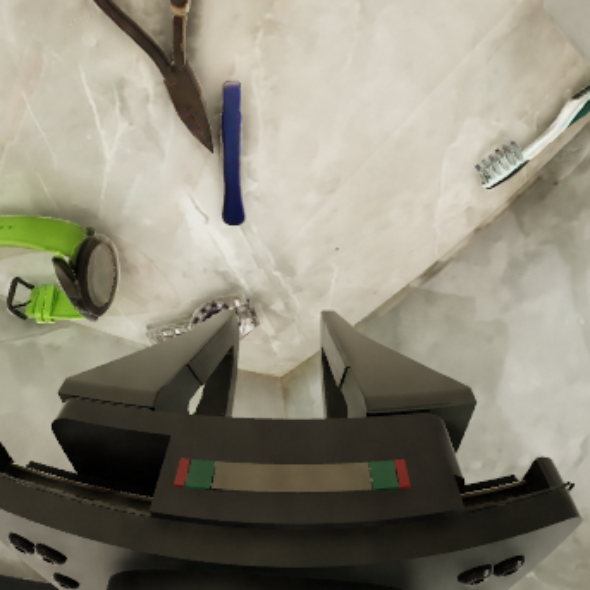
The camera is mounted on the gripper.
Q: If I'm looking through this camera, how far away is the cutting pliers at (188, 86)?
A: 5.6 inches.
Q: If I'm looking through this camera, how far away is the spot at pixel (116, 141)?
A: 6.6 inches.
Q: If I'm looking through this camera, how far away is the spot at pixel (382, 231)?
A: 9.5 inches.
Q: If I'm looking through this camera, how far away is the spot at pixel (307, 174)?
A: 7.8 inches.
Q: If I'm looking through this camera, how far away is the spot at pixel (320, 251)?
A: 9.8 inches.
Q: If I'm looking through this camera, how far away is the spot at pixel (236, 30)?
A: 5.2 inches.
